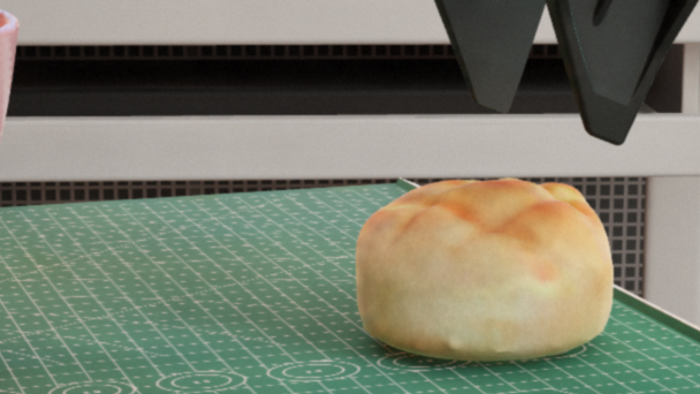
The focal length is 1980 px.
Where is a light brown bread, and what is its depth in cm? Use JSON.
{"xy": [494, 243], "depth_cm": 56.6}
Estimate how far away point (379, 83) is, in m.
1.39
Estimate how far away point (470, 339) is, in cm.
56.7
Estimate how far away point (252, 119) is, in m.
1.33
